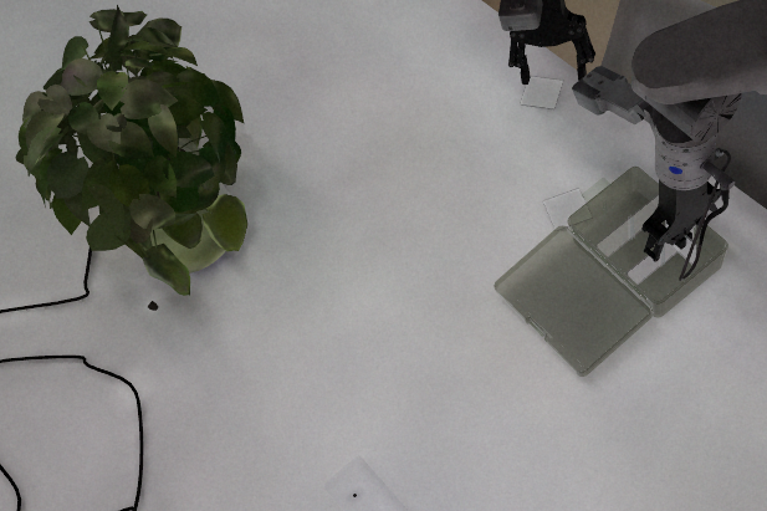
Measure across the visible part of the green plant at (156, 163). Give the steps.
True size ~ 29.8 cm
Endpoints: (62, 61), (236, 251)
Size in the image = sqrt((236 - 62)**2 + (251 - 61)**2) = 258 px
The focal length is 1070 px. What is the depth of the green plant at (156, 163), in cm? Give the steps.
Distance = focal length * true size / size in the image = 1070 * 29.8 / 258 = 123.6 cm
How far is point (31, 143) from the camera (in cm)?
119.3
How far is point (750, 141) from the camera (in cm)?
131.6
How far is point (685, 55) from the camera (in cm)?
88.6
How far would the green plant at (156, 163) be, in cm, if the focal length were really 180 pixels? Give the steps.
Distance = focal length * true size / size in the image = 180 * 29.8 / 258 = 20.8 cm
